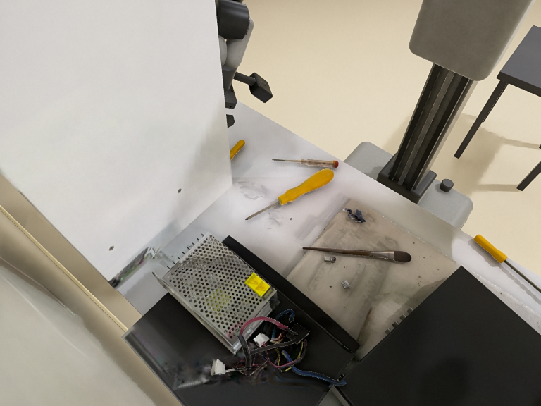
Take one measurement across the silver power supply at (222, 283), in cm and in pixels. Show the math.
Physical size ≈ 9.8 cm
Edge pixels: (192, 315), (243, 261)
Size in pixels = √((243 − 192)² + (315 − 261)²) = 74 px
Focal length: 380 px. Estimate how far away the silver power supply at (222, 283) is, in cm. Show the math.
Depth = focal length × physical size / size in pixels = 380 × 9.8 / 74 = 50.3 cm
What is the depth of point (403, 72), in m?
1.972
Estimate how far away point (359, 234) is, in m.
0.649
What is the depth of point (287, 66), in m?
2.011
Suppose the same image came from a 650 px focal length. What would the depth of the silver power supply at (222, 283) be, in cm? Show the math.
Depth = focal length × physical size / size in pixels = 650 × 9.8 / 74 = 86.1 cm
